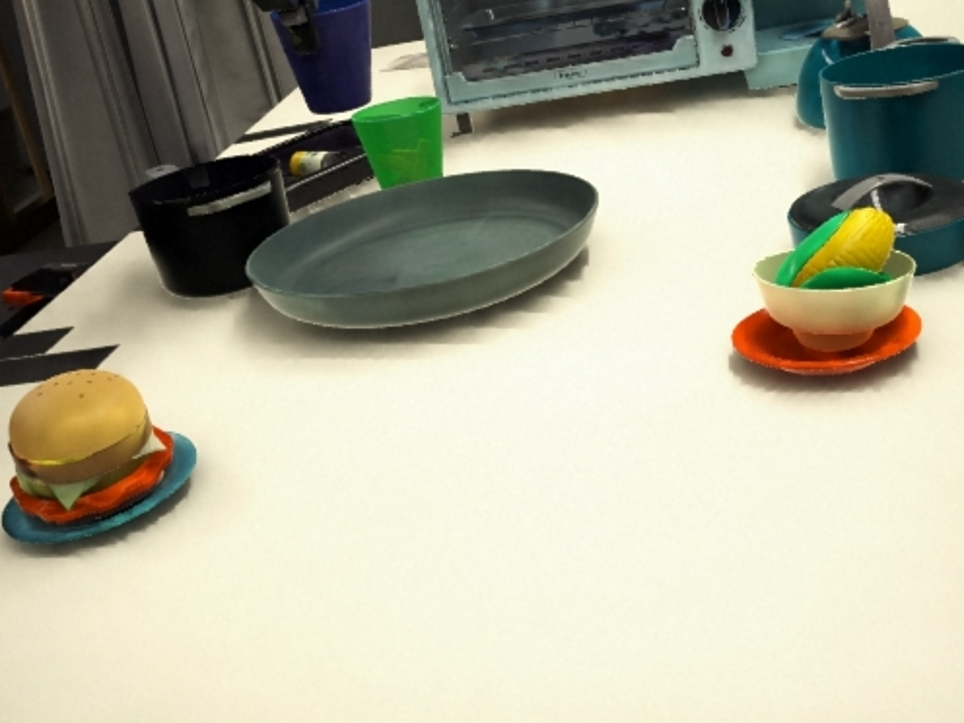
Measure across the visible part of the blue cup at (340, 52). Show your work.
Physical size ≈ 6.5 cm
Opposite edges: (290, 67), (370, 44)
Apparent size = √((370 - 290)² + (67 - 44)²) = 83 px
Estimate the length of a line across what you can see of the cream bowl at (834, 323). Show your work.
Physical size ≈ 7.0 cm
Opposite edges: (761, 300), (905, 300)
Apparent size = 905 - 761 = 144 px
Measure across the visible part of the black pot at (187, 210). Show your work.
Physical size ≈ 10.8 cm
Opposite edges: (143, 238), (289, 214)
Apparent size = √((289 - 143)² + (238 - 214)²) = 148 px
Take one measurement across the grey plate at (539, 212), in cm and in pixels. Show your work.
Physical size ≈ 24.4 cm
Opposite edges: (254, 284), (594, 216)
Apparent size = √((594 - 254)² + (284 - 216)²) = 347 px
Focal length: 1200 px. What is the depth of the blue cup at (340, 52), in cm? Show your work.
Distance from the camera = focal length × physical size / apparent size = 1200 × 6.5 / 83 = 94.0 cm
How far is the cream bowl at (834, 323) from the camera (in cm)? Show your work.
Distance from the camera = focal length × physical size / apparent size = 1200 × 7.0 / 144 = 58.3 cm
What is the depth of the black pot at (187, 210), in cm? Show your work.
Distance from the camera = focal length × physical size / apparent size = 1200 × 10.8 / 148 = 87.6 cm
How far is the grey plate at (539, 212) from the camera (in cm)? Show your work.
Distance from the camera = focal length × physical size / apparent size = 1200 × 24.4 / 347 = 84.4 cm
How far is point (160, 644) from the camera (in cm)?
49.4
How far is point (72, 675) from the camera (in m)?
0.485
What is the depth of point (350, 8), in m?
0.905
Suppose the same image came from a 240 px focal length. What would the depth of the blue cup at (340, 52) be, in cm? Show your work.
Distance from the camera = focal length × physical size / apparent size = 240 × 6.5 / 83 = 18.8 cm
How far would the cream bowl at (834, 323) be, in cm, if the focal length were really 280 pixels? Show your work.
Distance from the camera = focal length × physical size / apparent size = 280 × 7.0 / 144 = 13.6 cm
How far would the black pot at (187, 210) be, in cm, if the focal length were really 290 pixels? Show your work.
Distance from the camera = focal length × physical size / apparent size = 290 × 10.8 / 148 = 21.2 cm
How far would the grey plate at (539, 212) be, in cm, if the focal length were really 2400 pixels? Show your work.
Distance from the camera = focal length × physical size / apparent size = 2400 × 24.4 / 347 = 168.8 cm
